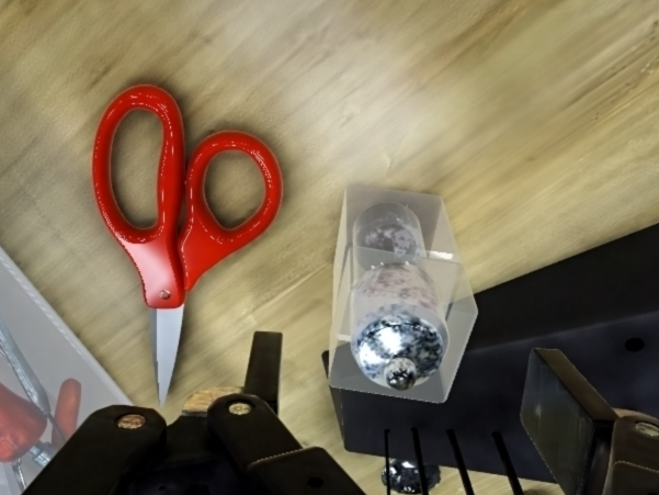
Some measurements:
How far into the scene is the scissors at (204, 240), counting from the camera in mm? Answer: I'd estimate 257 mm.
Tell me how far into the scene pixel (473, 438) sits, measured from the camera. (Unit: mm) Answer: I'd estimate 292 mm.
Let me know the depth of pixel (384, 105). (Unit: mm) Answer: About 238 mm.
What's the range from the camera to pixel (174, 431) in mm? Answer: Pixel (174, 431) sits about 119 mm away.
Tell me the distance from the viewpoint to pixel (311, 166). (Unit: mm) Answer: 251 mm or so.
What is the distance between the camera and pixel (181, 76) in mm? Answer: It's roughly 234 mm from the lens.
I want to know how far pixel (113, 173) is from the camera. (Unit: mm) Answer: 255 mm.
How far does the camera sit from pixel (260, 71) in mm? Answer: Roughly 233 mm from the viewpoint.
